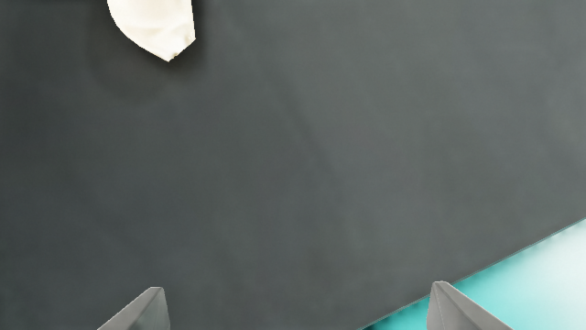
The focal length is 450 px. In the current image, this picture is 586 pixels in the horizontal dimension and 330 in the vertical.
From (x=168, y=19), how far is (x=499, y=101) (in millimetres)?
115

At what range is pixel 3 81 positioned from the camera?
0.152m

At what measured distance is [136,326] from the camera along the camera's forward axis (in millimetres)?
86

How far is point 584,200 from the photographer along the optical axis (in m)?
0.149

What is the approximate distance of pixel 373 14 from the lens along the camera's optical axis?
6.15 inches

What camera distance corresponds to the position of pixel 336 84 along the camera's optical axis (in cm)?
15.3

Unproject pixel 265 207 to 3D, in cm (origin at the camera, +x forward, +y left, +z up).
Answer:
(14.8, 0.9, -1.4)

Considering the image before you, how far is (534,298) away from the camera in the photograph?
158mm

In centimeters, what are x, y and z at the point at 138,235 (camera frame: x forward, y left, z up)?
(14.6, 5.0, -2.3)

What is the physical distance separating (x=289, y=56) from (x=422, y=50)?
4.6cm

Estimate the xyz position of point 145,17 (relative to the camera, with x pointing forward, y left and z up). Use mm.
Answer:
(149, 49, 49)

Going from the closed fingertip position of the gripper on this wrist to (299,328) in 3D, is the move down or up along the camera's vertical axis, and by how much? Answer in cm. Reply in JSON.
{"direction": "down", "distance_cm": 1.9}

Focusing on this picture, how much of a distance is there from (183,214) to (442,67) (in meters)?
0.101

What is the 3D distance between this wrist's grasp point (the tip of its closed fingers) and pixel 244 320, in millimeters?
43

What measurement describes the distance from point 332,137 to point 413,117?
0.028 metres

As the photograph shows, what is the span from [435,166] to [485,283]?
0.047 meters

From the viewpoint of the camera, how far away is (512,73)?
154 millimetres

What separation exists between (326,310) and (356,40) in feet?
0.298

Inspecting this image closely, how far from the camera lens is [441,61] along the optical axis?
0.507ft

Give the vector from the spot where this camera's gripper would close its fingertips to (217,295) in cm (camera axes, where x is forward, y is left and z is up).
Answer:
(3.7, 2.6, -0.9)

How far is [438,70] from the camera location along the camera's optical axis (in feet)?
0.506

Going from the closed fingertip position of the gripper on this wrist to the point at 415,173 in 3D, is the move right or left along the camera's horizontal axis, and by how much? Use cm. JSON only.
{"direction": "right", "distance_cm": 4.0}
